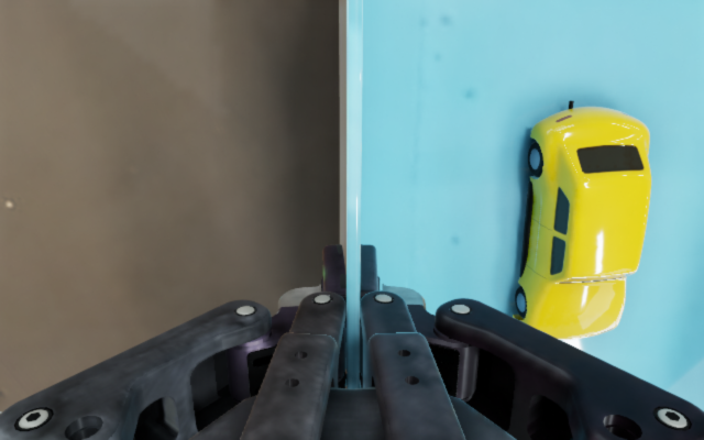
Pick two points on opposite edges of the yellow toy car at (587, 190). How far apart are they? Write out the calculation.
True span ≈ 10.3 cm
Edges: (573, 339), (595, 106)
Apparent span = √((595 − 573)² + (339 − 106)²) = 234 px
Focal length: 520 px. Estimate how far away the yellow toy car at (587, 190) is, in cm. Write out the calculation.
Depth = focal length × true span ÷ apparent span = 520 × 10.3 ÷ 234 = 22.9 cm
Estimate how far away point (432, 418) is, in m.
0.084
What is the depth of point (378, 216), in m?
0.227
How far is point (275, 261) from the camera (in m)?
0.291
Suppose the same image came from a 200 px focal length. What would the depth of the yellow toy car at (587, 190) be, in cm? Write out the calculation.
Depth = focal length × true span ÷ apparent span = 200 × 10.3 ÷ 234 = 8.8 cm
